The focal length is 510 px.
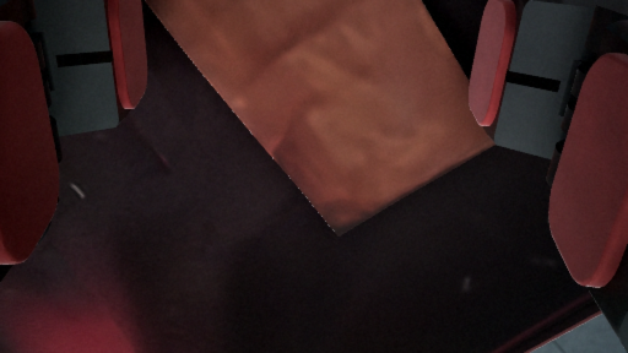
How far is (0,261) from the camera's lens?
74 millimetres

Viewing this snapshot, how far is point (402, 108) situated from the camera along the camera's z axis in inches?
7.02

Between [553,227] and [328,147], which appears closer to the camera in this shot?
[553,227]

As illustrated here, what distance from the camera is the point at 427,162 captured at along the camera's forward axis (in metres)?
0.188

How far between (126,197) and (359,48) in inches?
4.25

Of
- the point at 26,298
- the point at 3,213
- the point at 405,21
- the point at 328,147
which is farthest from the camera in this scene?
the point at 26,298

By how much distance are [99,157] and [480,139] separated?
142 mm

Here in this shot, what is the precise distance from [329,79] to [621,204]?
11.6cm

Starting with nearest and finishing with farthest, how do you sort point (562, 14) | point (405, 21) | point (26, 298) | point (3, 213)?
1. point (3, 213)
2. point (562, 14)
3. point (405, 21)
4. point (26, 298)

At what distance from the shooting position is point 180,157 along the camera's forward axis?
0.633 feet

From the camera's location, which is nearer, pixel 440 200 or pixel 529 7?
pixel 529 7

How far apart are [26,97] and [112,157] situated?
0.386 ft

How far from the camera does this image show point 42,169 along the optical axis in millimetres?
86

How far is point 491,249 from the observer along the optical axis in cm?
21.0

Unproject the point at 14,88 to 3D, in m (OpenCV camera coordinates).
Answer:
(-0.045, -0.013, 0.075)

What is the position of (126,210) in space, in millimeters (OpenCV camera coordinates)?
(-75, 14, 203)

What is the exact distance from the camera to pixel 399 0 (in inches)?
6.36

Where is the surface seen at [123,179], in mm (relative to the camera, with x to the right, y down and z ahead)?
(-74, 1, 197)

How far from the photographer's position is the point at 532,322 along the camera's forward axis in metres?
0.228

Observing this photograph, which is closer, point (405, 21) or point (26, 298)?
point (405, 21)

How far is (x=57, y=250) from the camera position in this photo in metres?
0.212

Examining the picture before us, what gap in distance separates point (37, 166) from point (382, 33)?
0.116 meters

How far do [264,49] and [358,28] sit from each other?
0.032m
